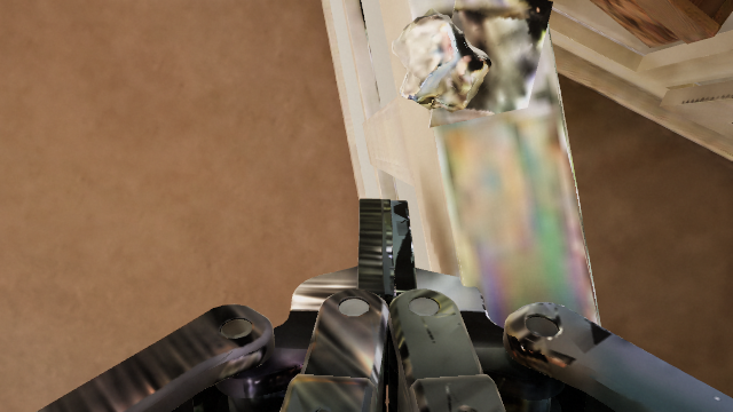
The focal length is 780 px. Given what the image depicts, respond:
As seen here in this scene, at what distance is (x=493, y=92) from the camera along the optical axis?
14.2cm

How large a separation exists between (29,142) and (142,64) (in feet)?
0.637

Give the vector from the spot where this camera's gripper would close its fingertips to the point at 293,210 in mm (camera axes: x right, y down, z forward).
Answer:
(-108, -1, 942)

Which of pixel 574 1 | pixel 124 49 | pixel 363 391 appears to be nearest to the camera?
pixel 363 391

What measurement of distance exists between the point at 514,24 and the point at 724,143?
1.088 meters

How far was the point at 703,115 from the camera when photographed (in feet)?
3.175

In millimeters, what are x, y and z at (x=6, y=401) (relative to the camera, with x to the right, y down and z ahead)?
(-521, 282, 1130)

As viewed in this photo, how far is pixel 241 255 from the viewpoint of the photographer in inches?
44.19

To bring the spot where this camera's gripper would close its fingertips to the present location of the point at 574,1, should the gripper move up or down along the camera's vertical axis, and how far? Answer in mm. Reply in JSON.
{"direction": "up", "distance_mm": 272}

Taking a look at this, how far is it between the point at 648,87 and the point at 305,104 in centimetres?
47.8

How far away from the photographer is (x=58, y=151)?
1.101 meters

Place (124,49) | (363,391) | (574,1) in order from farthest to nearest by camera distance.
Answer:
1. (124,49)
2. (574,1)
3. (363,391)

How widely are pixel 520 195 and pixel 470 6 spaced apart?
3.6cm

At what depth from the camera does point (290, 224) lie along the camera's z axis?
112.1 centimetres

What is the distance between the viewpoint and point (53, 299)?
3.671 ft

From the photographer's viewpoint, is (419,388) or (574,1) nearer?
(419,388)

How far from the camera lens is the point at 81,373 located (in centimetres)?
113.0

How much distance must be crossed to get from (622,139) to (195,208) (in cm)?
62.2

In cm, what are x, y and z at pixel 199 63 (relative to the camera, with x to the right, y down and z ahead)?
(-23.4, -20.0, 109.7)

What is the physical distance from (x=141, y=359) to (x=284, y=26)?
1018 millimetres

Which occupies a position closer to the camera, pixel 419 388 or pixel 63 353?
pixel 419 388

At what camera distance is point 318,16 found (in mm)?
1096

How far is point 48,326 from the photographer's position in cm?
112.2

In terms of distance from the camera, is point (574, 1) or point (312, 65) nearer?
point (574, 1)

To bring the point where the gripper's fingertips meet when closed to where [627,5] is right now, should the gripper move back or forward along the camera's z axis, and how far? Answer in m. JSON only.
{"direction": "forward", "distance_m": 0.467}

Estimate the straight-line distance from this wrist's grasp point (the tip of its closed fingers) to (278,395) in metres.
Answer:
0.056

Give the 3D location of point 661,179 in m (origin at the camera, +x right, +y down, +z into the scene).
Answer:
(0.428, -0.039, 1.133)
